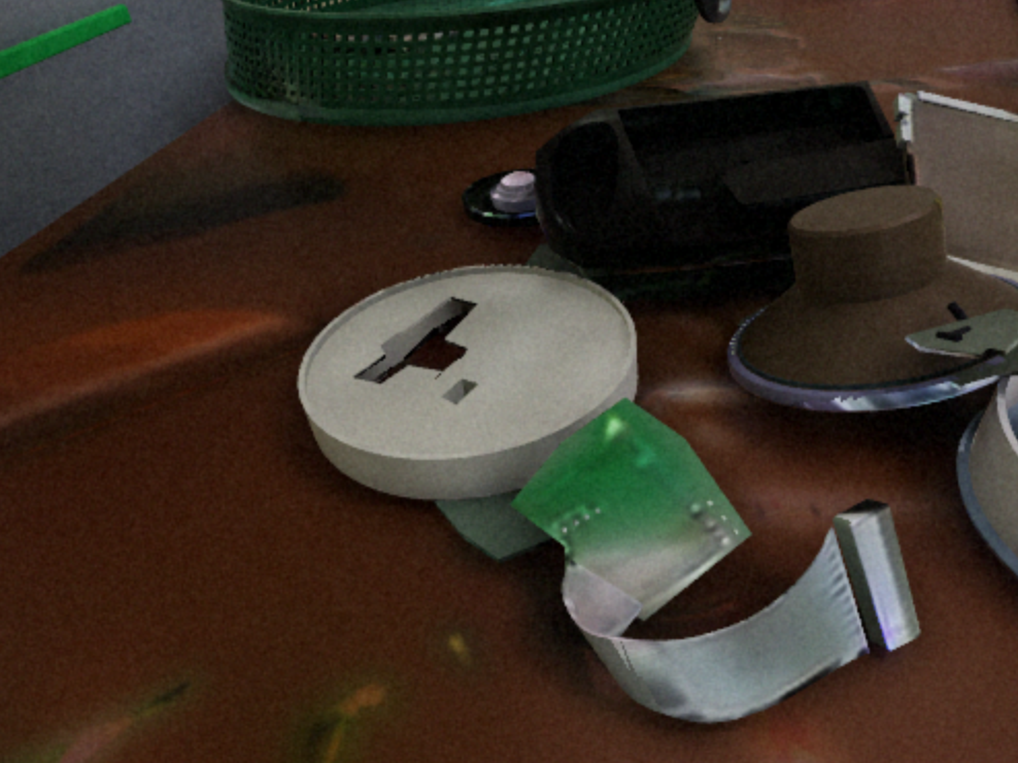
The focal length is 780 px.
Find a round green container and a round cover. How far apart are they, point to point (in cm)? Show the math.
Round green container: at (491, 50), depth ≈ 33.4 cm
Round cover: at (522, 380), depth ≈ 17.9 cm
Gap across the image ≈ 14.9 cm
Depth gap = 33.4 − 17.9 = 15.5 cm
Total distance = √(gap across the image² + depth gap²) = √(14.9² + 15.5²) = 21.5 cm
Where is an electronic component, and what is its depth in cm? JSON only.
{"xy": [625, 541], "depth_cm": 14.0}
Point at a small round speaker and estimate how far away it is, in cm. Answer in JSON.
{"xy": [866, 252], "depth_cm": 16.2}
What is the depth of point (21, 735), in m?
0.132
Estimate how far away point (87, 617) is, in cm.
15.0
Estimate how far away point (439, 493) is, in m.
0.163
